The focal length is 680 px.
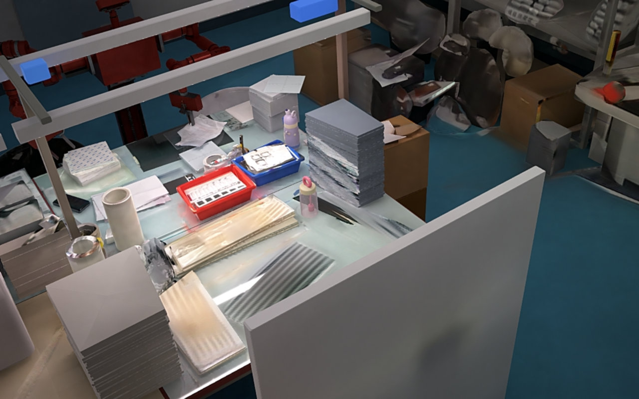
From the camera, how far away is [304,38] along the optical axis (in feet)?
7.917

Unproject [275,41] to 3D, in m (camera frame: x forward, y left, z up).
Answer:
(2.358, 0.154, 0.551)

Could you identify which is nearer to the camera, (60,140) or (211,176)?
(211,176)

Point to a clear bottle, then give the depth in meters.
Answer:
[309,207], 2.802 meters

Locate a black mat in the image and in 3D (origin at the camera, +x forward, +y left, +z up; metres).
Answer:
(157,153), at (3.304, 0.794, 0.223)

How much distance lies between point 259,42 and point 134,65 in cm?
124.5

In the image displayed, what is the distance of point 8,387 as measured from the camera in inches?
87.82

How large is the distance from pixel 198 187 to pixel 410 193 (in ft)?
3.585

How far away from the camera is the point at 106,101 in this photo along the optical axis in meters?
2.094

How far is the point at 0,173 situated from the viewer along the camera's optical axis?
3.660 m

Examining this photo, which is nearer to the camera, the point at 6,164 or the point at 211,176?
the point at 211,176

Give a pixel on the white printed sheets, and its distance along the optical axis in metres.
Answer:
(89, 153), 3.207 metres

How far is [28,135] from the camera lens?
2003 millimetres

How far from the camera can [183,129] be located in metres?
3.403

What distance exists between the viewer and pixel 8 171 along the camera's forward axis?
372.1 cm

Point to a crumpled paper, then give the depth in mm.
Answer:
[192, 133], 3402 mm

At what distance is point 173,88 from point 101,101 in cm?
24.1

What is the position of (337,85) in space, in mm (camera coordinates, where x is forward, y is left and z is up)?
(5070, -133, 859)

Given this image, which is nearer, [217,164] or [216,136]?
[217,164]

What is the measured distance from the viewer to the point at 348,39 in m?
4.934

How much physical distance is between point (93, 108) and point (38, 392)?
94.7 cm
